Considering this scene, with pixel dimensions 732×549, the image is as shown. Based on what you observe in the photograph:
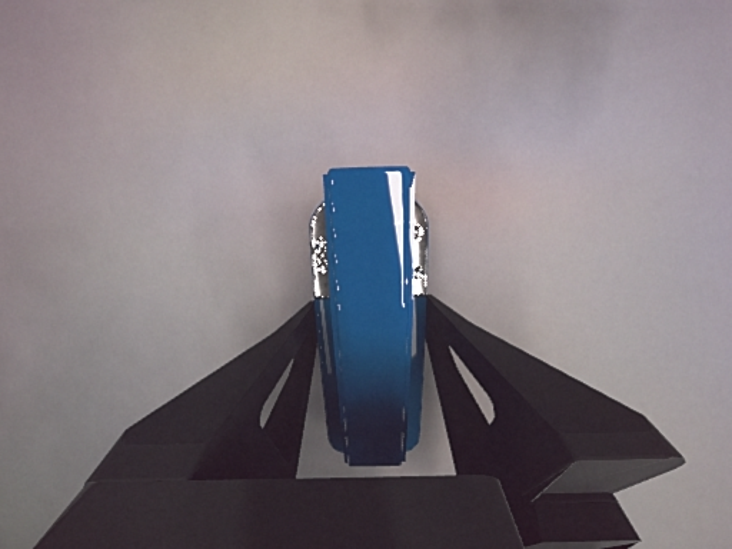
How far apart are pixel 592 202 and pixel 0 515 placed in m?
0.430

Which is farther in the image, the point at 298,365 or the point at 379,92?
the point at 379,92

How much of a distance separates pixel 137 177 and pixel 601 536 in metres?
0.225

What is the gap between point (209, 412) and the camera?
1.82 inches

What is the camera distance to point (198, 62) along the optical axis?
122 mm

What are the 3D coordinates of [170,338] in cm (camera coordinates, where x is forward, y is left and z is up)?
(13.7, 12.2, -4.0)

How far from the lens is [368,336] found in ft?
0.214

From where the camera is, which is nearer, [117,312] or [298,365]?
[298,365]

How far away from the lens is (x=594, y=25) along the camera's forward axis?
0.382 ft

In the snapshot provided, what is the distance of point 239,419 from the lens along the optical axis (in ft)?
0.160

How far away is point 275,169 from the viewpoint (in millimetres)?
127

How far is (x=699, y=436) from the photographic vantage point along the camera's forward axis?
133 mm

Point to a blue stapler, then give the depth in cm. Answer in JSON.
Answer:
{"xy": [381, 215], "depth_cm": 6.0}

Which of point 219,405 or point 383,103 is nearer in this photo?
point 219,405

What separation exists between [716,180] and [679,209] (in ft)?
0.075

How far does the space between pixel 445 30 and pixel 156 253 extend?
0.207m

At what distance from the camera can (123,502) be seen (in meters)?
0.034

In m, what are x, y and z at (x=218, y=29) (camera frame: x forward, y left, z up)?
(0.121, 0.081, 0.134)
